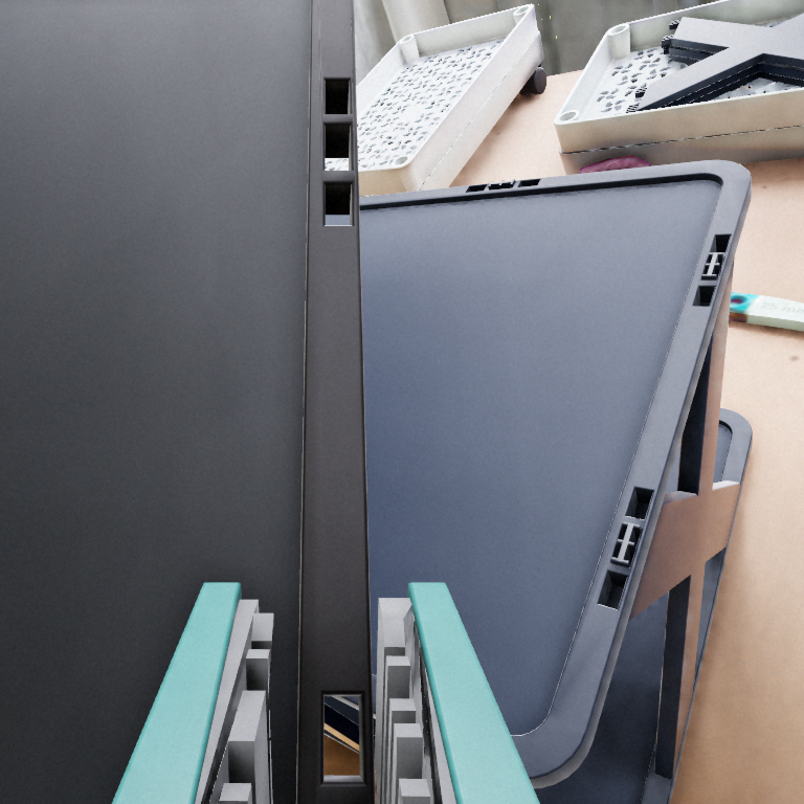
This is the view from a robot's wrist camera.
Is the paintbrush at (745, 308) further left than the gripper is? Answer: nope
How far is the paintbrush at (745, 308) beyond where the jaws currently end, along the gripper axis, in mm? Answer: 348 mm in the pointing direction.
